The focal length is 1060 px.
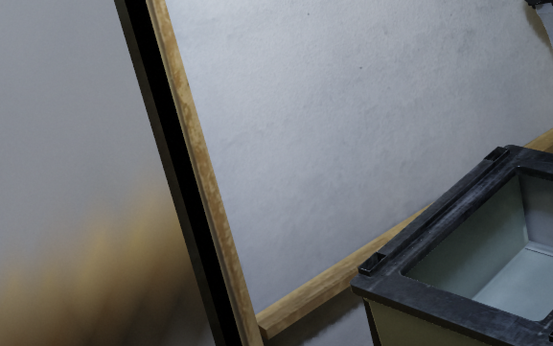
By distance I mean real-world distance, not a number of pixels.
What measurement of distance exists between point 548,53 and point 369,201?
46.2cm

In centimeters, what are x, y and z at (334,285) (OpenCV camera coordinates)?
(9.5, 18.2, 172.3)

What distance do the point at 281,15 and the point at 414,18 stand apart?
0.269 metres

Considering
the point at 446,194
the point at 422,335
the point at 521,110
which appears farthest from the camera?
the point at 521,110

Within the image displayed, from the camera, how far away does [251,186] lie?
161.6 cm

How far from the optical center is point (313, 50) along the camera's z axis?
1609 millimetres

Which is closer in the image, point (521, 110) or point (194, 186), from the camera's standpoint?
point (194, 186)

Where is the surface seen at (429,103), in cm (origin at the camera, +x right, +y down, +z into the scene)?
(25.9, -11.6, 179.2)

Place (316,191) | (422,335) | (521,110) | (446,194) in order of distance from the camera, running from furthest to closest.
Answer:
(521,110)
(316,191)
(446,194)
(422,335)

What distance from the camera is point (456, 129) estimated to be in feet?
6.072

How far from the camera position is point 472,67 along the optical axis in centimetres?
182.8

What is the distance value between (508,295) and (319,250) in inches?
13.26

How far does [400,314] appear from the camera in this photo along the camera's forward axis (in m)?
1.341

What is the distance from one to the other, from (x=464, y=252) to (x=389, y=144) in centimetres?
30.5

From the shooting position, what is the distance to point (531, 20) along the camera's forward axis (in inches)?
74.09

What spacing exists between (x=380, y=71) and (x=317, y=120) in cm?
14.0

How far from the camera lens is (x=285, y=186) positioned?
1656 millimetres

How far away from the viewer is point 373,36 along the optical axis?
5.486 ft

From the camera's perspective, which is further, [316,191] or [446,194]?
[316,191]

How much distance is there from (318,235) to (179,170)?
1.039ft

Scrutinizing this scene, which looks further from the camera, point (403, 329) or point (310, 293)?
point (310, 293)

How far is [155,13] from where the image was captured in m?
1.379

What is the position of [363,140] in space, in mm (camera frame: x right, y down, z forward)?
(142, -53, 1726)
